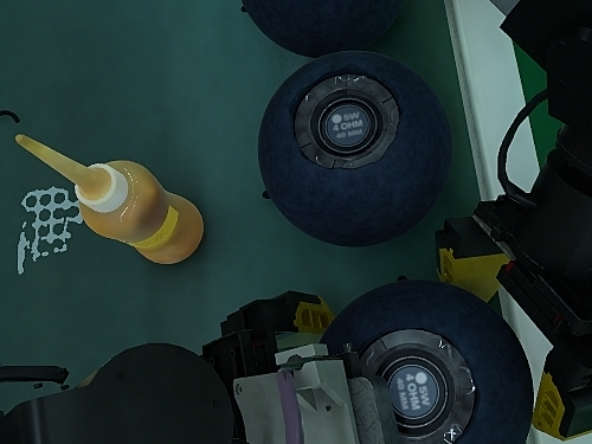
### From where this photo was taken, how far away is pixel 180,250?
Options: 81 millimeters | 258 millimeters | 145 millimeters | 459 millimeters
459 millimeters

### Estimate how far from the lens pixel 238,384 is.
Options: 322 millimeters | 1475 millimeters | 690 millimeters
322 millimeters

### how far away is the dark blue speaker @ 343,186 from the camera in this shot
Options: 355 millimeters | 524 millimeters | 774 millimeters | 1144 millimeters
355 millimeters

### Tell me the distance from the viewpoint to pixel 540,57.
Options: 233 millimeters | 552 millimeters | 358 millimeters | 151 millimeters
233 millimeters

### What depth does the camera see pixel 496,320 at?
Options: 176 millimeters | 326 millimeters
326 millimeters

